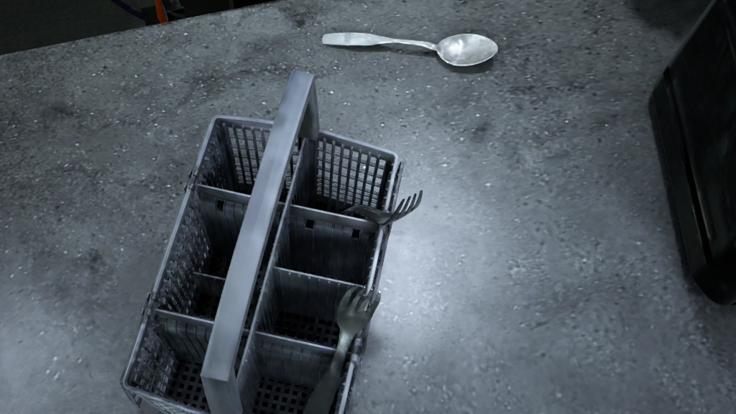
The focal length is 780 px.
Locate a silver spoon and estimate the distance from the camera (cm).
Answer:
[486, 49], 76.9 cm

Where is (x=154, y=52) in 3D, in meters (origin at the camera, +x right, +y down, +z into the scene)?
(-0.209, -0.151, 0.760)

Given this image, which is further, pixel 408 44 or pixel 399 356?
pixel 408 44

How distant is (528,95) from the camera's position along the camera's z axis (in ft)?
2.510

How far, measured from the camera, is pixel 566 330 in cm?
66.8

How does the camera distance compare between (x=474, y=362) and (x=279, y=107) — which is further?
(x=474, y=362)

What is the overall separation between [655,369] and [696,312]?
0.222ft

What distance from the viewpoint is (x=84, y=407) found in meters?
0.619

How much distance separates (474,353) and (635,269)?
16.9 centimetres

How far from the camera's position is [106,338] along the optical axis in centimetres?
64.2

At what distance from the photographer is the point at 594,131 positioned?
0.752 meters

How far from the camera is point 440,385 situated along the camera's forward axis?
25.29 inches

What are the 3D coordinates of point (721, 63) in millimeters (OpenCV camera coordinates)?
(284, -115, 622)

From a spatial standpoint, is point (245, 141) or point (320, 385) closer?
point (320, 385)

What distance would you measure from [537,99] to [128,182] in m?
0.398

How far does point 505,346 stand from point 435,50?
29.9 cm

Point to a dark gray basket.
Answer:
[304,361]

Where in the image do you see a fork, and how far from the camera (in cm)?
[359, 320], 52.4 cm

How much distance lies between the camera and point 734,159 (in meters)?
0.606

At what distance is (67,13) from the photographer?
192.9 cm
